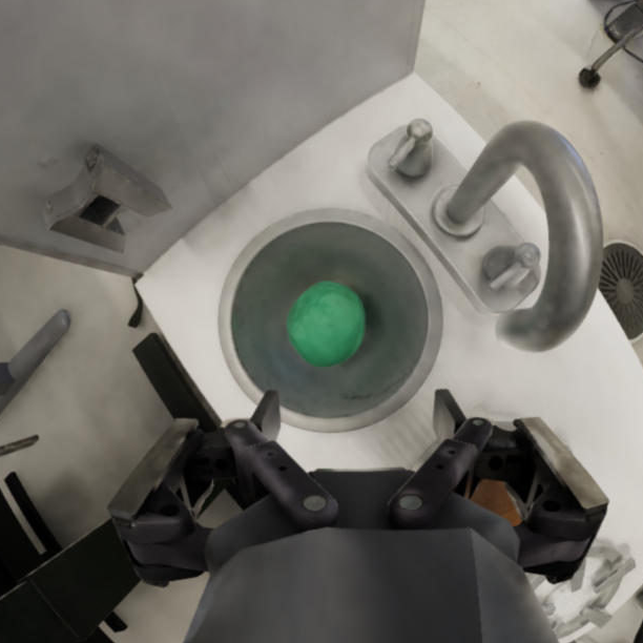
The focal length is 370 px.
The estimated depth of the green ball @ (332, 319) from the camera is 0.259m.
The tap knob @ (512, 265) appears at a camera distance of 0.186m.
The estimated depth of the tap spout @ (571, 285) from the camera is 0.096m.
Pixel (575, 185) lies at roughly 0.087m from the camera.
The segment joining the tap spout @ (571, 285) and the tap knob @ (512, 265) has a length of 0.097m.
